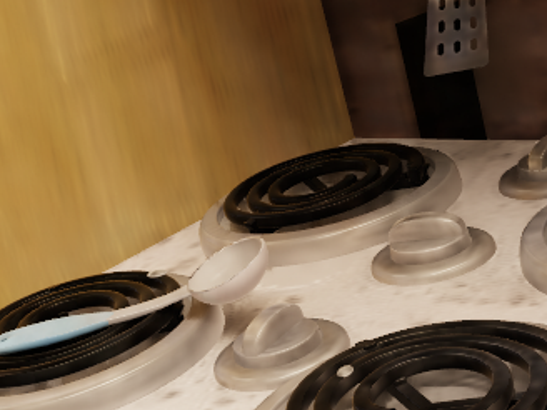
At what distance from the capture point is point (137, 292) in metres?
0.580

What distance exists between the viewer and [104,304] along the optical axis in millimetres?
587

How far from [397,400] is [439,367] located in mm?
18

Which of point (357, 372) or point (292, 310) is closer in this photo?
point (357, 372)

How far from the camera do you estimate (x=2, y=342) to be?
53.9 centimetres

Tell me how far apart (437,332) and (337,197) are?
0.182 m

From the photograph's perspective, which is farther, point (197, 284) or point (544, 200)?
point (544, 200)

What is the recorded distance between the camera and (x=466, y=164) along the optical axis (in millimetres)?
693

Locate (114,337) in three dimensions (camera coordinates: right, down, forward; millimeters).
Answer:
(-64, 54, 532)

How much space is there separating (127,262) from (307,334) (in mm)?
198

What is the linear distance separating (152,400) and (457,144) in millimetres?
287

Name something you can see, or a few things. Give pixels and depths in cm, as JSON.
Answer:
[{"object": "blue-handled ladle", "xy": [235, 267], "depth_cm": 56.2}, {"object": "hob knob", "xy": [451, 240], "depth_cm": 56.1}, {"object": "hanging metal spatula", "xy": [451, 62], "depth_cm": 63.7}]

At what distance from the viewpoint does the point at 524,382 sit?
1.424 feet

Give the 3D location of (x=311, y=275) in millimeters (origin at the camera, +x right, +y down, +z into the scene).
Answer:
(17, 32, 596)

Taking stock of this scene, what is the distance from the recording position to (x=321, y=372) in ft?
1.488

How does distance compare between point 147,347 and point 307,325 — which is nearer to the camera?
point 307,325

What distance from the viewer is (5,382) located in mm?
525

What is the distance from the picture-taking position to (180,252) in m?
0.675
